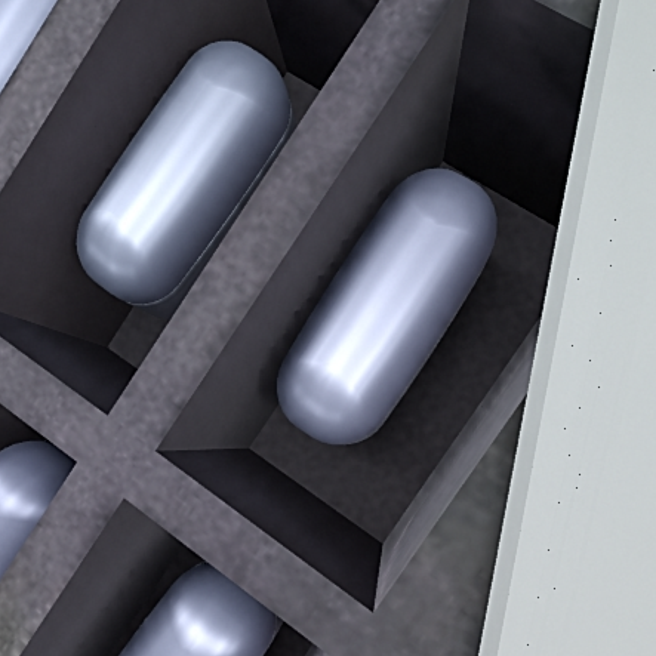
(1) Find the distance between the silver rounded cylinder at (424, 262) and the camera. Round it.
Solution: 11 centimeters
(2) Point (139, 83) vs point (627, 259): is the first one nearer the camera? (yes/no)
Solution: no
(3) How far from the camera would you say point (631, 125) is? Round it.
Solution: 9 centimeters
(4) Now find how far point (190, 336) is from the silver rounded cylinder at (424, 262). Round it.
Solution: 4 centimeters
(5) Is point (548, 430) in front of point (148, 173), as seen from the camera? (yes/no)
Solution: yes
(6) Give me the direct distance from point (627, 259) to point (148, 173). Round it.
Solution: 9 centimeters
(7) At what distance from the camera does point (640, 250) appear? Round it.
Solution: 8 centimeters
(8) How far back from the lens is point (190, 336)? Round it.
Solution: 10 centimeters
